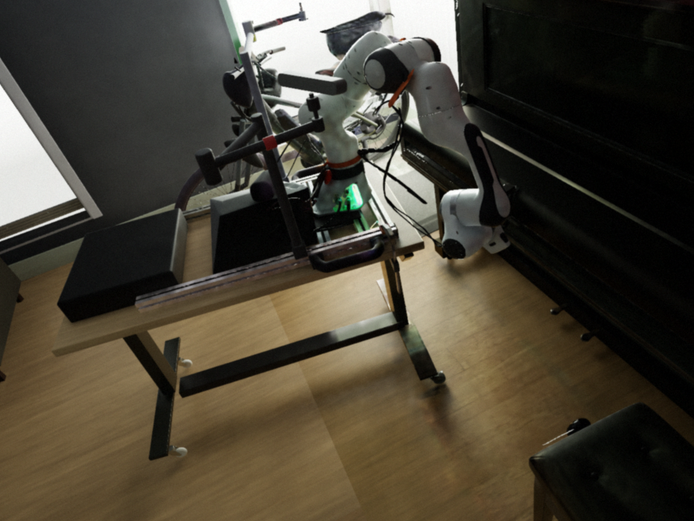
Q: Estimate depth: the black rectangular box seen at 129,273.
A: 150 centimeters.
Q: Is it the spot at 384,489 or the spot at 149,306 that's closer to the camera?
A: The spot at 149,306.
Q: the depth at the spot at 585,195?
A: 137 centimeters.
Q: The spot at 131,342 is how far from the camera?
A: 184 centimeters.
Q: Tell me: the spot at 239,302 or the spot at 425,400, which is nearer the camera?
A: The spot at 239,302.
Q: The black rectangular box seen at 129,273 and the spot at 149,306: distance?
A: 13 centimeters.
